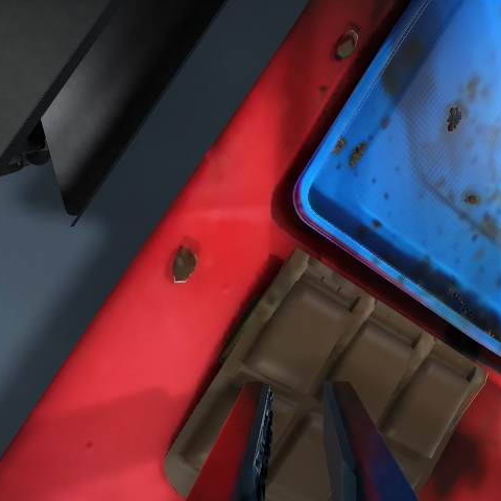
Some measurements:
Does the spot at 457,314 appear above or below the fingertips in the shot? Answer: above
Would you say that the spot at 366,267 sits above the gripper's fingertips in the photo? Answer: yes
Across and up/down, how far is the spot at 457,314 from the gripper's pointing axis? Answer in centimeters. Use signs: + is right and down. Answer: (7.1, -2.6)
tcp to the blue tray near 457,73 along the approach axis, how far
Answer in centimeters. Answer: 3.7
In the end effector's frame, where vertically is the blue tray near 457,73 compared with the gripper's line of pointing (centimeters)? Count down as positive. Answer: -13.1
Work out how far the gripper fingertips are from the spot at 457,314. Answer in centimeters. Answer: 8.7
